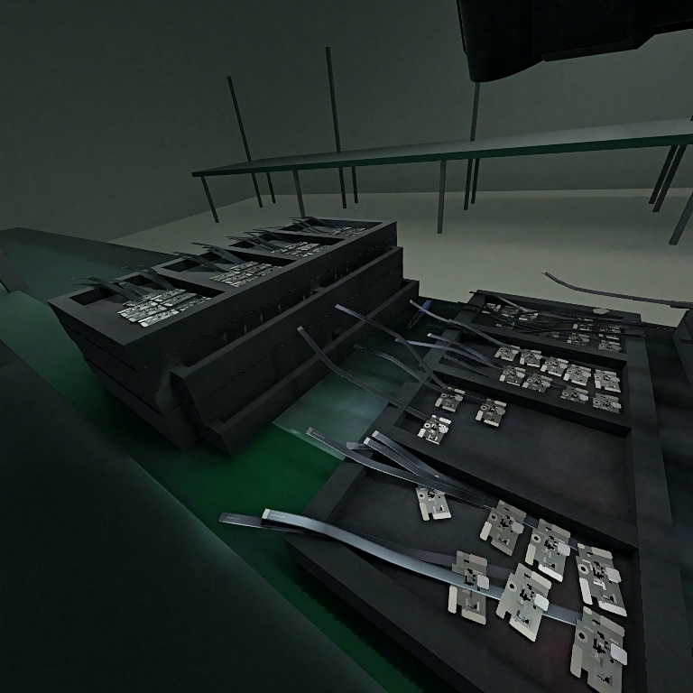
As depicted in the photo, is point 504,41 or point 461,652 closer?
point 461,652

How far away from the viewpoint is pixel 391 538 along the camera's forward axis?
0.230m

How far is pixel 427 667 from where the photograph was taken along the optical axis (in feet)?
0.611

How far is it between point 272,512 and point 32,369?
0.547 metres

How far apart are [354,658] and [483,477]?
0.147 metres

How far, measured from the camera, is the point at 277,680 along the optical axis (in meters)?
0.187

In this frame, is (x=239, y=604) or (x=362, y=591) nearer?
(x=362, y=591)

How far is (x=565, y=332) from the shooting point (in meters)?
0.435

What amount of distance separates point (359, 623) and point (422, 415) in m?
0.175

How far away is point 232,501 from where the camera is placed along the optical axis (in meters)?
0.287

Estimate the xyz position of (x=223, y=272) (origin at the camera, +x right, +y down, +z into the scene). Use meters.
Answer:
(-0.178, -0.106, 0.454)

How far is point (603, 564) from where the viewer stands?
0.203 meters

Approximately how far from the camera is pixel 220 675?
19.2cm

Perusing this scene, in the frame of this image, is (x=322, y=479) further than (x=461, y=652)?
Yes

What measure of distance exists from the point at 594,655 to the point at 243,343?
1.113 ft

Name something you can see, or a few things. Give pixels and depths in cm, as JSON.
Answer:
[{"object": "circuit board", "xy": [475, 614], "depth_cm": 18.8}, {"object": "dark grey tray", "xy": [626, 504], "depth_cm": 23.6}]

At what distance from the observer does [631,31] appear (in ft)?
0.756

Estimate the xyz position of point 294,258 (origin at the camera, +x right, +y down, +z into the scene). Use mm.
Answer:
(-72, -122, 435)
